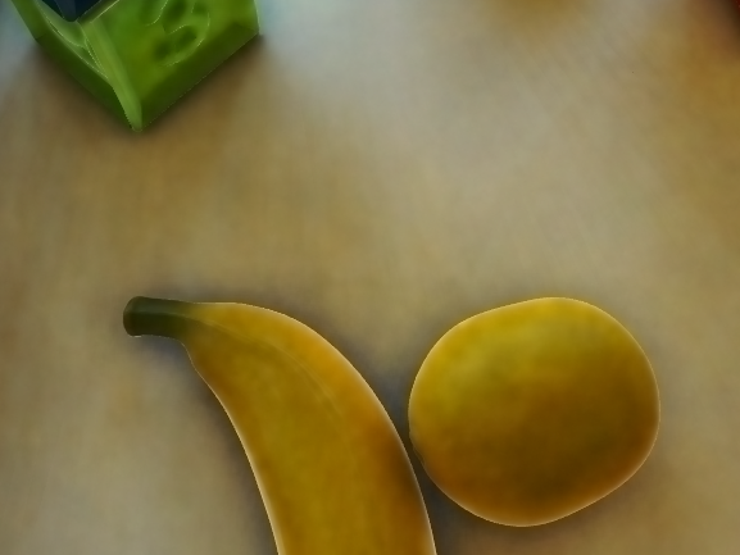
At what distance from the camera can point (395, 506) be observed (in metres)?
0.171

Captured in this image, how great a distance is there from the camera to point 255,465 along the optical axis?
180mm

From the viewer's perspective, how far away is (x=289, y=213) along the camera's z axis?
0.764 feet

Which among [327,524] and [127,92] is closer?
[327,524]

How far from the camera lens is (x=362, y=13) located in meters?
0.257

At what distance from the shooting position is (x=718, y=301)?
22.6 centimetres

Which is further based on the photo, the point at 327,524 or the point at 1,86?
the point at 1,86

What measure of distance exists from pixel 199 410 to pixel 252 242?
0.176 feet

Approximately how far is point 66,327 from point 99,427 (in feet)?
0.106

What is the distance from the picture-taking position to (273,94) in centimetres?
24.7

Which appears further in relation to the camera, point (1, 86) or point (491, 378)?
point (1, 86)

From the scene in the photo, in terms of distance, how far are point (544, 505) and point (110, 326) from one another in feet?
0.437

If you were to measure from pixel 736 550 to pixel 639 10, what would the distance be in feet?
0.571

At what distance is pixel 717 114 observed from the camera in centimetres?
24.6

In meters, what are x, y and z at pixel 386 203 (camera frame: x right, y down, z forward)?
(0.005, -0.023, 0.235)

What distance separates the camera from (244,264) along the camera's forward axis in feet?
0.746

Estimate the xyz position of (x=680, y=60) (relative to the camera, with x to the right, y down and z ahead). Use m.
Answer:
(0.103, -0.072, 0.253)

